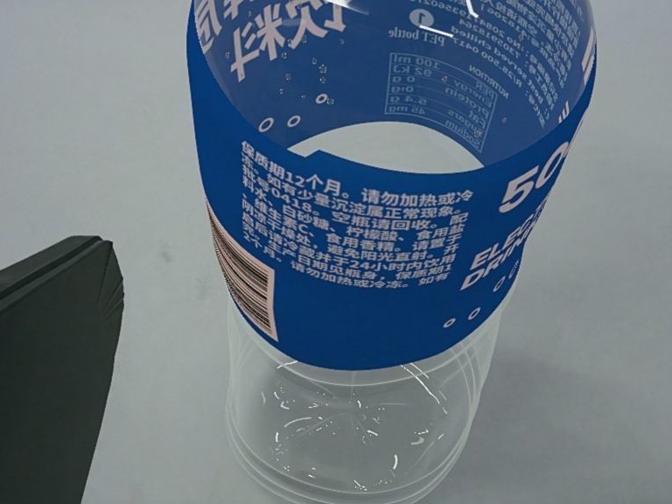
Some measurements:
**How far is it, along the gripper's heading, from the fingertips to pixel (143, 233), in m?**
about 0.109 meters

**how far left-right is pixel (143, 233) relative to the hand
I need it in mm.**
left: 91 millimeters

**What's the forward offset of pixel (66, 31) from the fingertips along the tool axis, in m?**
about 0.188 meters

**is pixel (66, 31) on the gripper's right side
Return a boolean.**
false

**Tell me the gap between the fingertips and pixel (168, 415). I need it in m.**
about 0.182 meters

